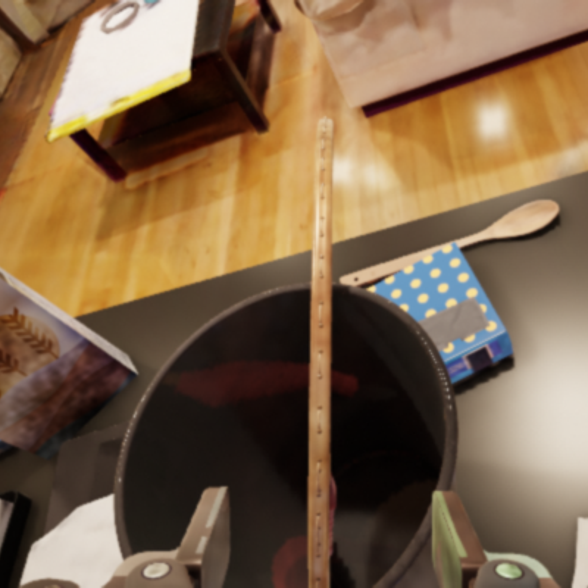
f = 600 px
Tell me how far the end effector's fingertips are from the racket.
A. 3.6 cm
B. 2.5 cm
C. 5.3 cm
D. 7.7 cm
D.
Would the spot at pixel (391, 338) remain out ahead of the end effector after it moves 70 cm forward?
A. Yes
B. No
B.
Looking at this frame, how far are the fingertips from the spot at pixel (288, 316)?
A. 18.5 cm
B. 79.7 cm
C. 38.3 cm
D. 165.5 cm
C.
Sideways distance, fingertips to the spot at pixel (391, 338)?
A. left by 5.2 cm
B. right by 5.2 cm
B.
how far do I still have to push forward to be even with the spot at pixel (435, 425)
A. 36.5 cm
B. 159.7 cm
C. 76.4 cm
A.
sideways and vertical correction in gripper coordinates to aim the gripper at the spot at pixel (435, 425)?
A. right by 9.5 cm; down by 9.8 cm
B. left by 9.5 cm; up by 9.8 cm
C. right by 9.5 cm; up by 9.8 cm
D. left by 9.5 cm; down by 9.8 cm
A.
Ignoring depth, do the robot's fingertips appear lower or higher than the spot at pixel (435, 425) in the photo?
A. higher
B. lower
B.
